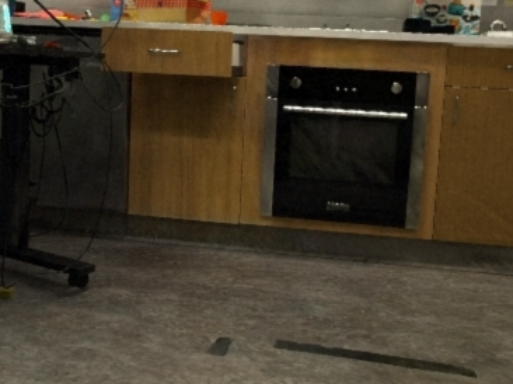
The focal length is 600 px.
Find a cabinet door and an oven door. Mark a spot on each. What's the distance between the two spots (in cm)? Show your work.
Cabinet door: at (167, 173), depth ≈ 238.4 cm
Oven door: at (346, 177), depth ≈ 225.9 cm
Gap across the image ≈ 69.2 cm
Depth gap = 238.4 - 225.9 = 12.5 cm
Total distance = sqrt(gap across the image^2 + depth gap^2) = sqrt(69.2^2 + 12.5^2) = 70.3 cm
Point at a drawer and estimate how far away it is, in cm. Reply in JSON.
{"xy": [466, 70], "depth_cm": 218.2}
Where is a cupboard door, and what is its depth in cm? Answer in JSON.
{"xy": [494, 188], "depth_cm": 221.3}
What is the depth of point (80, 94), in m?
2.36
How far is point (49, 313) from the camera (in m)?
1.71
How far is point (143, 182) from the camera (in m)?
2.40
